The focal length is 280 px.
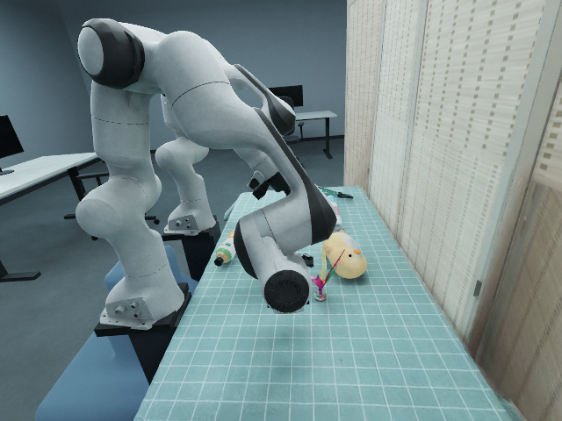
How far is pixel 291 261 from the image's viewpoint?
0.456m

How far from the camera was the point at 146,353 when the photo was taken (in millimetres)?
812

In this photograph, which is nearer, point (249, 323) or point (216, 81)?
point (216, 81)

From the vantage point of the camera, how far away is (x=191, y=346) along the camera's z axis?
707 millimetres

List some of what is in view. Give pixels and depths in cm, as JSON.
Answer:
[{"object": "colourful toy", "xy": [321, 294], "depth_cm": 81.8}]

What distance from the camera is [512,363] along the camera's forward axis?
1.750 ft

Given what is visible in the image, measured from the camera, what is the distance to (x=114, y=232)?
60.0 centimetres

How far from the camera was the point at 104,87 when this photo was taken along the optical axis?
1.767ft

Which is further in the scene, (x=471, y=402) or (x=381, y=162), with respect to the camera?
(x=381, y=162)

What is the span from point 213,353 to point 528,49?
86.1 cm

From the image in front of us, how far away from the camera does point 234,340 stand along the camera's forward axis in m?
0.712

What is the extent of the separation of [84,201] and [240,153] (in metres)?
0.357

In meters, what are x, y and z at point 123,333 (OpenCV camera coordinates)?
(-0.423, 0.331, 0.757)

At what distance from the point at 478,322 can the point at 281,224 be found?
1.665 feet

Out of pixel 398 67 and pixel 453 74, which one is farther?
pixel 398 67

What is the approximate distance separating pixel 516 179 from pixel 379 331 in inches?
17.57

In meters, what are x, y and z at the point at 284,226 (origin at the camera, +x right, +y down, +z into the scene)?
(0.005, 0.026, 0.456)

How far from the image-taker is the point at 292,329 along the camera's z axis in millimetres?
731
